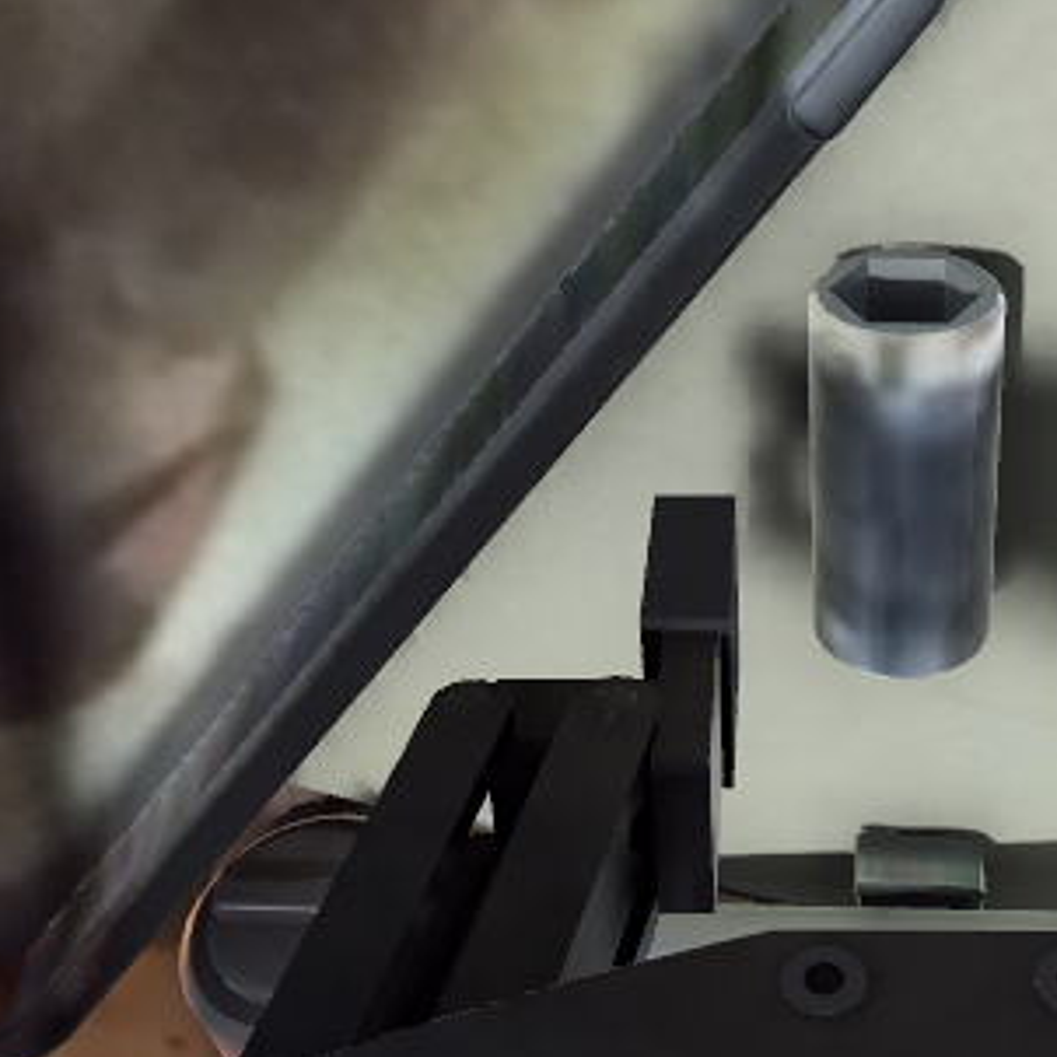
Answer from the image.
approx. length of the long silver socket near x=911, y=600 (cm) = 4.8
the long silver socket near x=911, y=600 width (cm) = 2.0
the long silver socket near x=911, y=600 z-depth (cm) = 21.0
